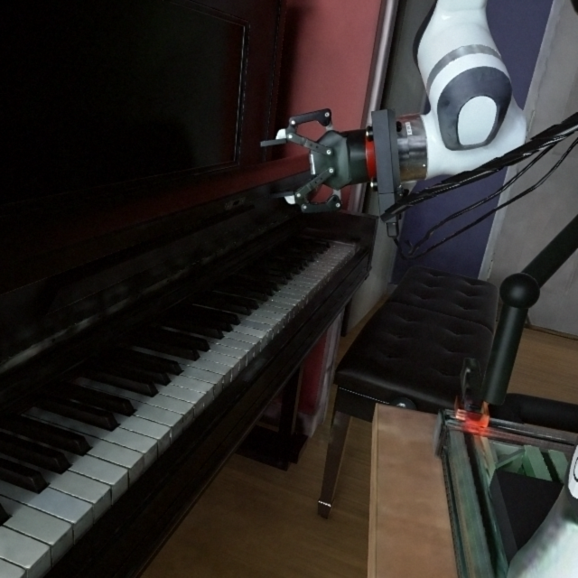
A string stretched from the spot at (x=79, y=28) to the spot at (x=330, y=317) would measure 63.4cm.
In this image, the spot at (x=330, y=317) is behind the spot at (x=426, y=41) by roughly 35.1cm.
From where the picture was taken, the spot at (x=343, y=417) is about 133.8cm away.
Looking through the camera, the spot at (x=229, y=454) is about 65.7cm away.
As for the spot at (x=10, y=499) and the spot at (x=385, y=175), the farther away is the spot at (x=385, y=175).
